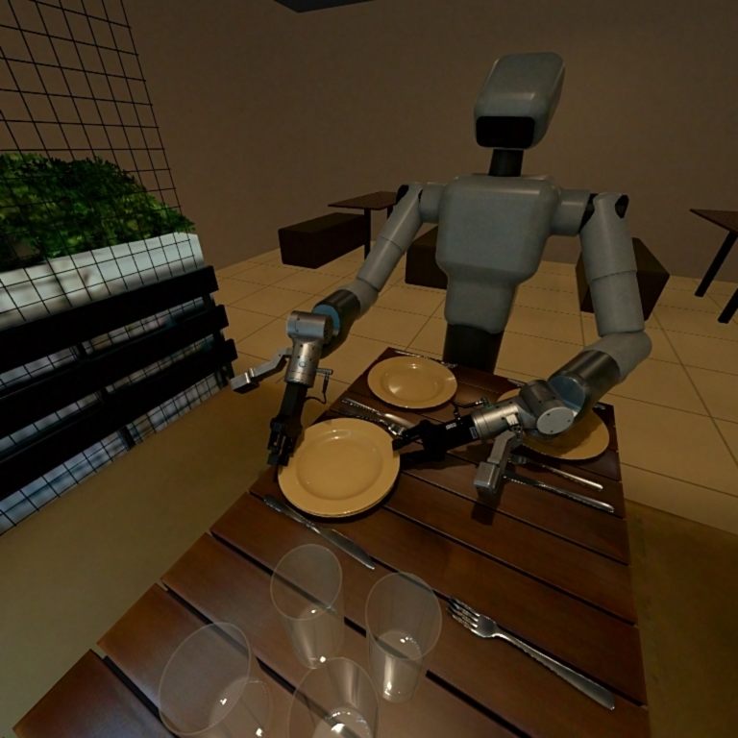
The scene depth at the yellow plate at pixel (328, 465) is 64.3 centimetres.
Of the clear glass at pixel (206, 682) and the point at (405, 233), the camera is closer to the clear glass at pixel (206, 682).
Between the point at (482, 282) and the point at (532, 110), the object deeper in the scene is the point at (482, 282).
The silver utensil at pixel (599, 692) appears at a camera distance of 38.3 centimetres.
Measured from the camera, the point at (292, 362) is 62.5 centimetres away.
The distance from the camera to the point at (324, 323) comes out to 63.4 centimetres.
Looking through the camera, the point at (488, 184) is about 75.4 centimetres away.
